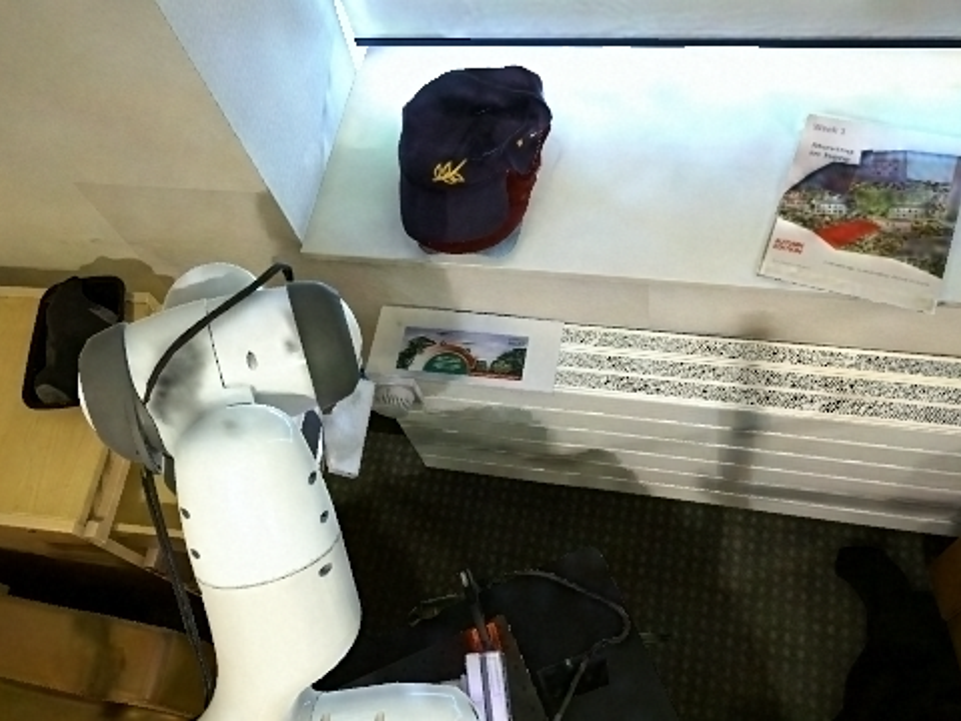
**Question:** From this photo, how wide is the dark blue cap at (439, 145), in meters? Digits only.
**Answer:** 0.20

